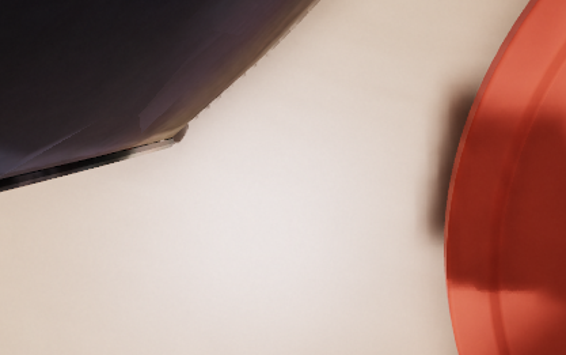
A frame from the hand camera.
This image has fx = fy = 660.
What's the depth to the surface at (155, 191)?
Somewhere near 0.146 m.
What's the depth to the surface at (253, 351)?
Somewhere near 0.148 m.
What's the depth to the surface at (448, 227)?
Somewhere near 0.121 m.
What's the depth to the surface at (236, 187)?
Somewhere near 0.141 m.
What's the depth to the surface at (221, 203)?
Somewhere near 0.143 m.
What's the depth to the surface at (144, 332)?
Somewhere near 0.155 m.
